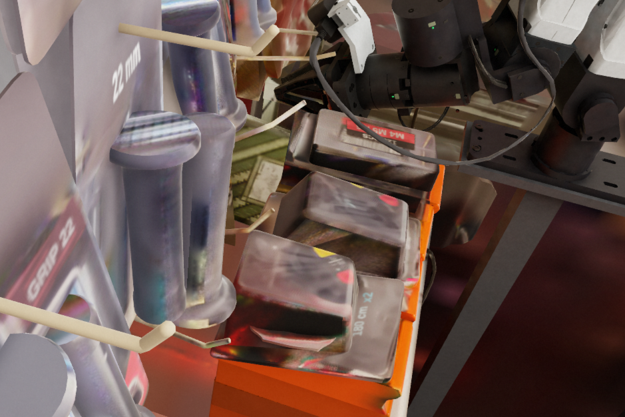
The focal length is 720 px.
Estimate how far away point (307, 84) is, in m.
0.76
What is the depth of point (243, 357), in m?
0.57
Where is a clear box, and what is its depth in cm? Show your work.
Pixel: (279, 285)
Edges: (299, 371), (334, 253)
Apparent span = √((334 - 299)² + (371 - 253)²) = 123 px
Physical span ≈ 10.0 cm
Depth = focal length · physical span / apparent span = 720 · 10.0 / 123 = 58.5 cm
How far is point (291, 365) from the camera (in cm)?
56.8
